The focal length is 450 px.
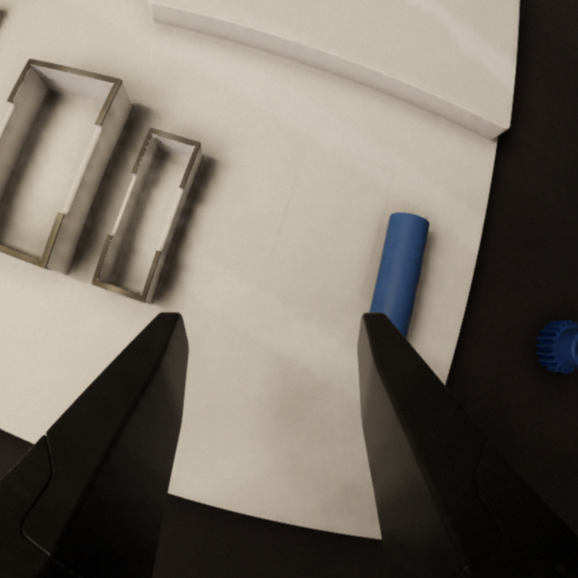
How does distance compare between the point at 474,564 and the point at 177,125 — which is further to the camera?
the point at 177,125

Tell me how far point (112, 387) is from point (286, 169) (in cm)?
11.2

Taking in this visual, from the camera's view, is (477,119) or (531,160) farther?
(531,160)

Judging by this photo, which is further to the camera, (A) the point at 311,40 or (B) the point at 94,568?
(A) the point at 311,40

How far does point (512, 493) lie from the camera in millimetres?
45

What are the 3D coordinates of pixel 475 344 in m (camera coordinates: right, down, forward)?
(0.075, 0.023, 0.170)

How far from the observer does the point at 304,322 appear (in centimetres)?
15.3

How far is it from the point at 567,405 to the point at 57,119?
24.6cm

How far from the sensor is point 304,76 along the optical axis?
0.159 m

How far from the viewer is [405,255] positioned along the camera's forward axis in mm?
145

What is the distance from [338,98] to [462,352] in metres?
0.110

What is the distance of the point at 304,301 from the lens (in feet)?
0.505

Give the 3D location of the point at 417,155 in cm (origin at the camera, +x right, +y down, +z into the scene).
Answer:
(4.9, -5.1, 16.4)

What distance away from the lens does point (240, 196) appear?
6.03 inches

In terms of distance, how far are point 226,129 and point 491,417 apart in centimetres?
15.4

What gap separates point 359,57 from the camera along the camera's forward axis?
0.487ft

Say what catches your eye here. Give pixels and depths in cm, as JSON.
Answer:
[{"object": "small blue gear", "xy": [569, 348], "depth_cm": 15.5}]

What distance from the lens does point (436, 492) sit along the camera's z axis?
46 mm
